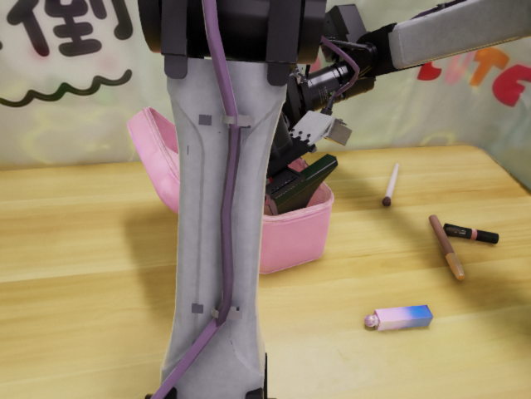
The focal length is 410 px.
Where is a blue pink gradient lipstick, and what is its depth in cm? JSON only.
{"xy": [380, 322], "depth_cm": 48.7}
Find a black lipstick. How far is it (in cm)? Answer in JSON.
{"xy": [452, 230], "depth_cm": 63.2}
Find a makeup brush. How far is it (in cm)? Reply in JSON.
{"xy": [387, 198], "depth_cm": 69.0}
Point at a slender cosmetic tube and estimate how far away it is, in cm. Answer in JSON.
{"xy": [445, 240], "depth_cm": 61.5}
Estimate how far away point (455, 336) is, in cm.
49.9
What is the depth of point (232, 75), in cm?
20.5
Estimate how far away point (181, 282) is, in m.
0.230
